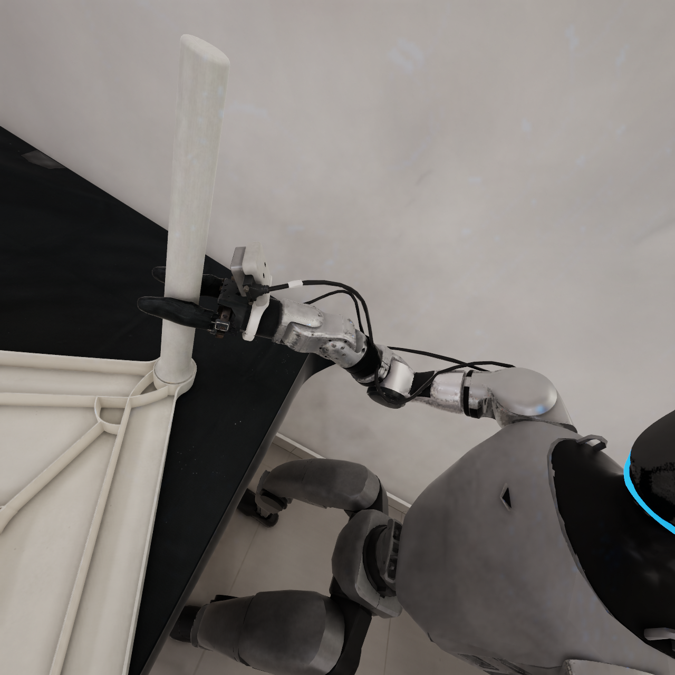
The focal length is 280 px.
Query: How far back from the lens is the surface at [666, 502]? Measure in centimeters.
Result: 18.5 cm.
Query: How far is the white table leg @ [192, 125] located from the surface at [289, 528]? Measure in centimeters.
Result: 125.6 cm.
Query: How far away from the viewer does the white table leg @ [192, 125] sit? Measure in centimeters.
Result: 19.0 cm.
